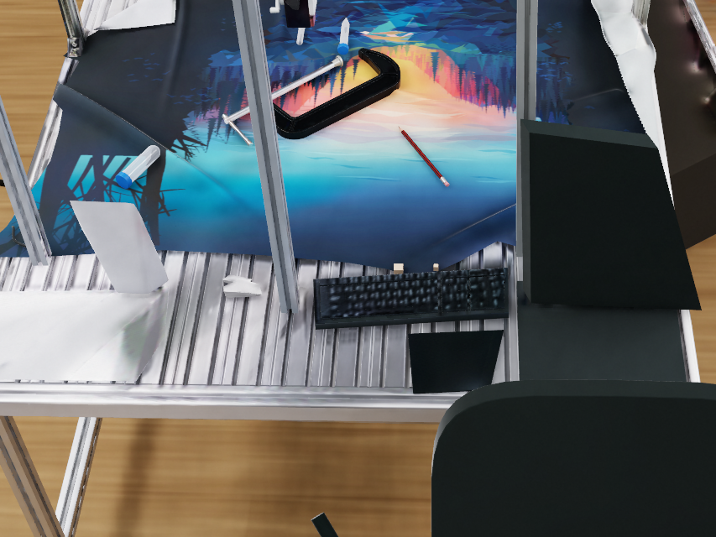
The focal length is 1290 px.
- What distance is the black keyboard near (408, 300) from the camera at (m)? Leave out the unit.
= 2.16
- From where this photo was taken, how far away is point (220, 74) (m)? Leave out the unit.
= 2.62
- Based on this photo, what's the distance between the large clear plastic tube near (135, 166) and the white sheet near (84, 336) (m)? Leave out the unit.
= 0.39
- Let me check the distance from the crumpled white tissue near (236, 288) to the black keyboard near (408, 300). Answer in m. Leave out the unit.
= 0.30
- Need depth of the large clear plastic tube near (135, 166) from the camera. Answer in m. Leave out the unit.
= 2.41
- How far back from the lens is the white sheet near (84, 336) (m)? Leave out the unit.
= 2.17
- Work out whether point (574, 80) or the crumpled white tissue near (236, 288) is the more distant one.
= point (574, 80)
